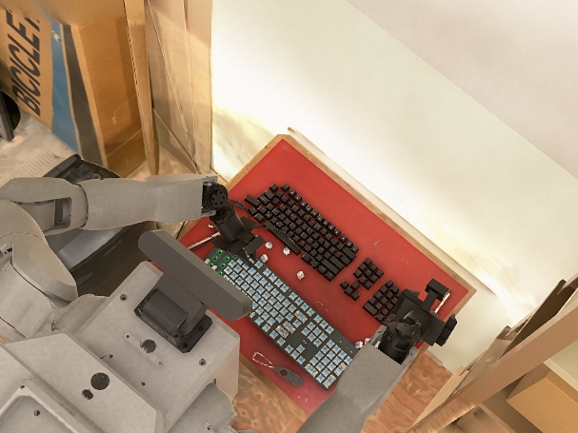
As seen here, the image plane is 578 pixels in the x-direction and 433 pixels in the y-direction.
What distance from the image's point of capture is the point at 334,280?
219.7cm

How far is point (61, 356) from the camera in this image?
116.7 centimetres

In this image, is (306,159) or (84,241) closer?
(306,159)

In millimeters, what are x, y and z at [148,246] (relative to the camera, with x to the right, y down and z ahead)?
(-189, 40, 1211)

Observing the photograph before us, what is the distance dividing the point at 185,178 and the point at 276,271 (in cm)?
37.4

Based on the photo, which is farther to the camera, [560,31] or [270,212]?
[270,212]

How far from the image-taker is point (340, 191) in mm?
2283

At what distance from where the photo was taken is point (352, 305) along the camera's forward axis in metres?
2.177

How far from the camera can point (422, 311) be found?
1.917m

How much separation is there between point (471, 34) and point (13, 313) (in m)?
0.896

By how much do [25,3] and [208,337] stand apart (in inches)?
59.08

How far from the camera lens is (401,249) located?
2.236m

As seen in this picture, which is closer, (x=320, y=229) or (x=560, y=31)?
(x=560, y=31)

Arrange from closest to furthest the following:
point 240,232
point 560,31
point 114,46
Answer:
point 560,31, point 240,232, point 114,46

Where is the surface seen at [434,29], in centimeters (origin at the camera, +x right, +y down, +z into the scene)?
(26.7, -34.2, 164.2)

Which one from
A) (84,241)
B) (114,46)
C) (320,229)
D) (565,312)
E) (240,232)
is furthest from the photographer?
(84,241)

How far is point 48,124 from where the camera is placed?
10.299 ft

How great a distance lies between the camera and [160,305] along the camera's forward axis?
47.35 inches

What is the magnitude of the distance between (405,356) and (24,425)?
0.898 m

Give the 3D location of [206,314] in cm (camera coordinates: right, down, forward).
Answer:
(-11.8, 13.9, 127.8)

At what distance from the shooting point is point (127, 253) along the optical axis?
274.7 centimetres

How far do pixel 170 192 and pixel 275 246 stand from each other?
15.44 inches

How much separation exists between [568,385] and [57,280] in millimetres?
879
